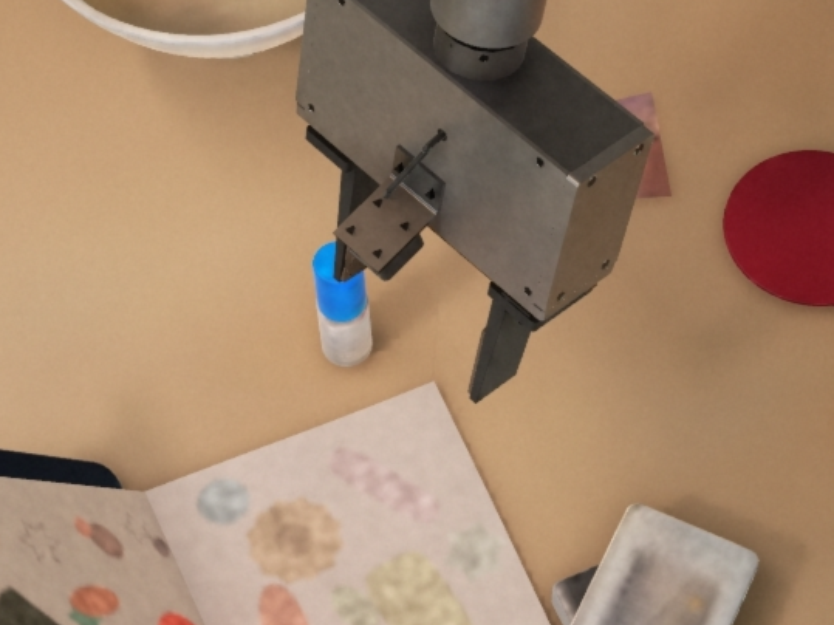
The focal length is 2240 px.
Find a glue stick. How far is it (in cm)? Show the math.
Pixel: (348, 351)
Opposite edges: (320, 334), (371, 330)
Span in the image = sqrt((371 - 320)^2 + (334 - 330)^2) = 51 px
Actual span: about 2.5 cm
Distance from the camera = focal length * actual span / span in the image = 2240 * 2.5 / 51 = 109.8 cm
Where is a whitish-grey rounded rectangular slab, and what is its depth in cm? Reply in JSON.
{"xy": [647, 605], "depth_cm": 102.4}
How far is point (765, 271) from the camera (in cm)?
113.5
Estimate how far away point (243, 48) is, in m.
1.12
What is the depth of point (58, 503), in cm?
103.5
